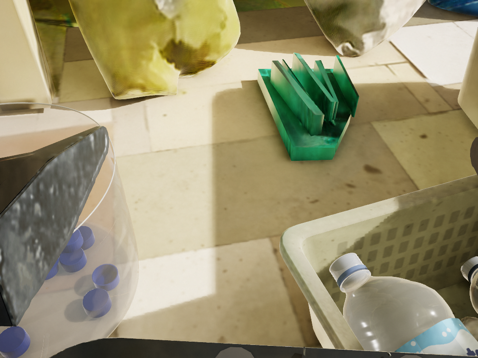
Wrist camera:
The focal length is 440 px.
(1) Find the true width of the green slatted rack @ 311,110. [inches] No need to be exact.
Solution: 6 in
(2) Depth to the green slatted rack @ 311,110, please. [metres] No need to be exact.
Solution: 0.67 m
